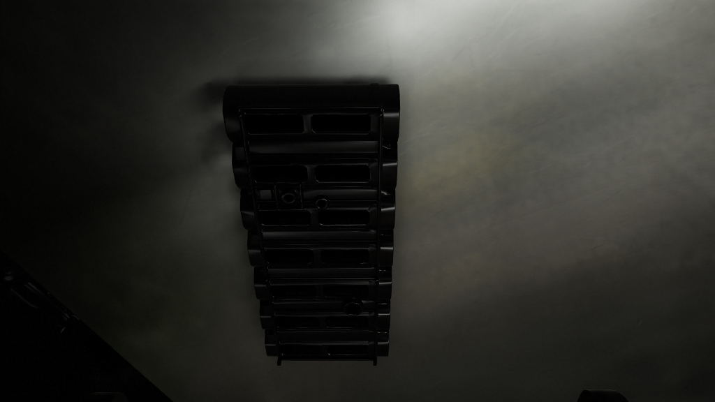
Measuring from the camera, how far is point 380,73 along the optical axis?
18.1 centimetres

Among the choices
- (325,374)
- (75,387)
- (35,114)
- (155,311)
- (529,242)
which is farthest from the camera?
(75,387)

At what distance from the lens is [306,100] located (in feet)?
0.550

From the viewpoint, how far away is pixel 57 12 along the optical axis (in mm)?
169

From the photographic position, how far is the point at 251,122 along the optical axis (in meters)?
0.188

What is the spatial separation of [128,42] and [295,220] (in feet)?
0.317

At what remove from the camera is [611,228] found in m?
0.222

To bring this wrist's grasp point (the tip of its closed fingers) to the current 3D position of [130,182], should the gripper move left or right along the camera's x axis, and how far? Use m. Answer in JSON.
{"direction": "left", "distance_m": 0.102}

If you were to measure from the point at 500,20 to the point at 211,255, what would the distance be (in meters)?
0.170

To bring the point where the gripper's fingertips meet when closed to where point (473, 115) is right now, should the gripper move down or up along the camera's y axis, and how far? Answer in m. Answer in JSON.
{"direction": "up", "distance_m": 0.070}

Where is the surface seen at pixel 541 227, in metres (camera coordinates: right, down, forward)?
(0.088, 0.013, 0.222)

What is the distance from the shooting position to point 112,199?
0.705 feet

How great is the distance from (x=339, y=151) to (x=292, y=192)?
26 millimetres

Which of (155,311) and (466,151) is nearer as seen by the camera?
(466,151)

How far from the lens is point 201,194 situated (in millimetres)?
213

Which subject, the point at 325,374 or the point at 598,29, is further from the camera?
the point at 325,374

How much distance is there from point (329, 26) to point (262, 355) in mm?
196

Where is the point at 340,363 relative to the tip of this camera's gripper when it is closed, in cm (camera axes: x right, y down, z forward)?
(-1.0, 6.4, 17.9)

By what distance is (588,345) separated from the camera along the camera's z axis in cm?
27.0

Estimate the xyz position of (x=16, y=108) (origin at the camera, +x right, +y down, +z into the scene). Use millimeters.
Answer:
(-140, -38, 190)

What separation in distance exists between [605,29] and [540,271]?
121 mm

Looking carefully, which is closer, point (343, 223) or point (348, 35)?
point (348, 35)

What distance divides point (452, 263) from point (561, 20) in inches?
4.77

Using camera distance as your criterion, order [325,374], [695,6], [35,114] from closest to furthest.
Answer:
1. [695,6]
2. [35,114]
3. [325,374]

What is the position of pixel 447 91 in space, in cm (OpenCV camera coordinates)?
(3.6, -4.4, 18.5)

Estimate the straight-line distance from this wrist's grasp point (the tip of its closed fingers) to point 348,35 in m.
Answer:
0.120

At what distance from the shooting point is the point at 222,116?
19.1 centimetres
